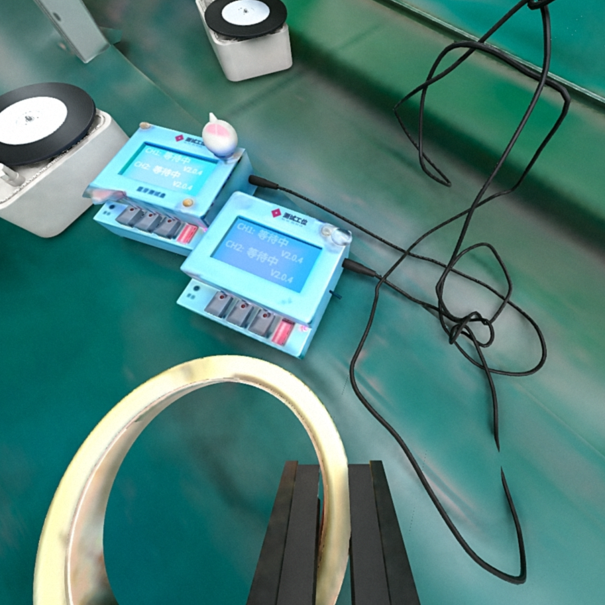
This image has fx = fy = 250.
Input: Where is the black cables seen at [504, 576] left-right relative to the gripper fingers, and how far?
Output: 0.084 m right
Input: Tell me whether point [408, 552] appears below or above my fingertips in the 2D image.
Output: below
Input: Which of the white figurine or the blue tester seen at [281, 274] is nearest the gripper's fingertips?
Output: the blue tester
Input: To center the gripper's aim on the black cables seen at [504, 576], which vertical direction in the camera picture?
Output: down
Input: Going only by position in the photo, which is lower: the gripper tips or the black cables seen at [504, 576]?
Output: the black cables seen at [504, 576]
